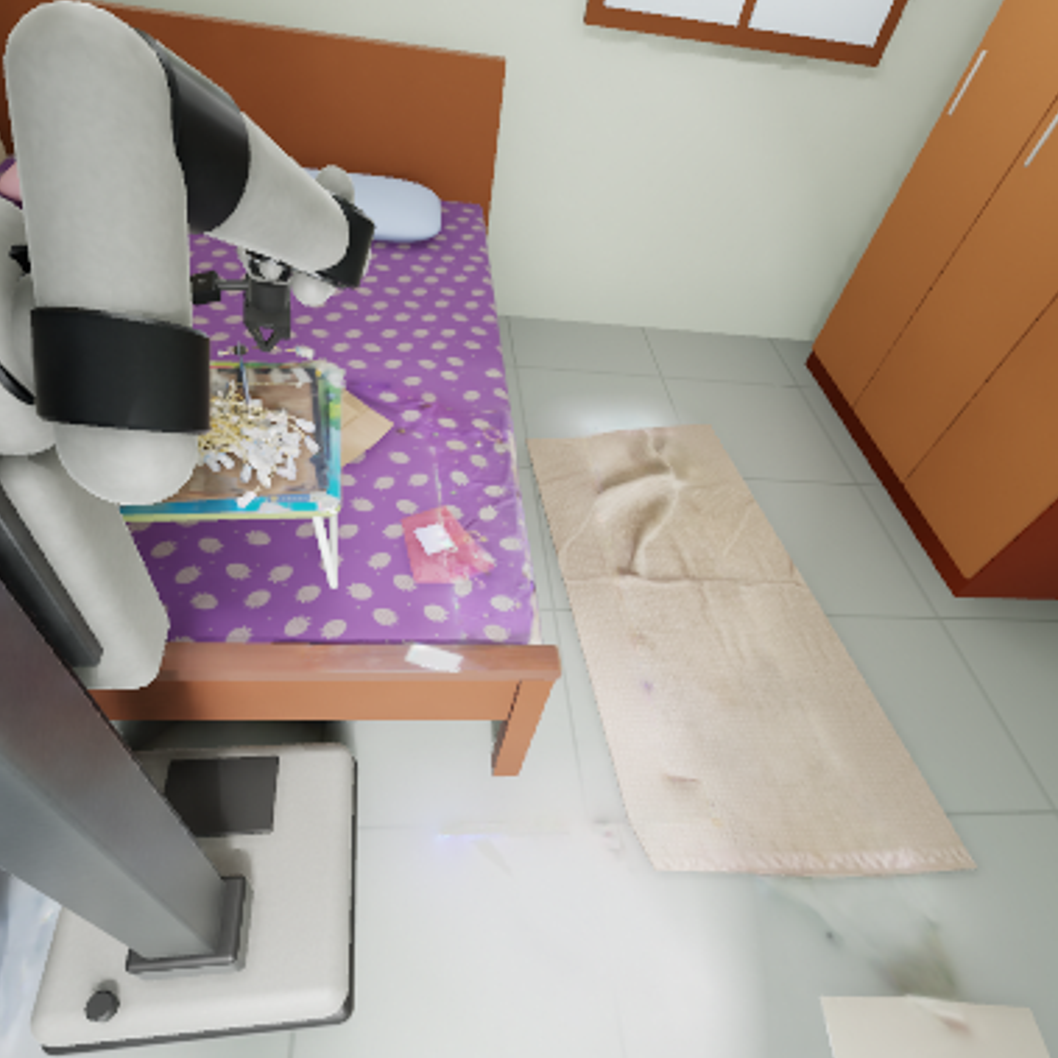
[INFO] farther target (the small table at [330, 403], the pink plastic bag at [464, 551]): the pink plastic bag
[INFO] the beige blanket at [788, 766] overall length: 1.48 m
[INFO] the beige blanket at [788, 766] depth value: 1.59 m
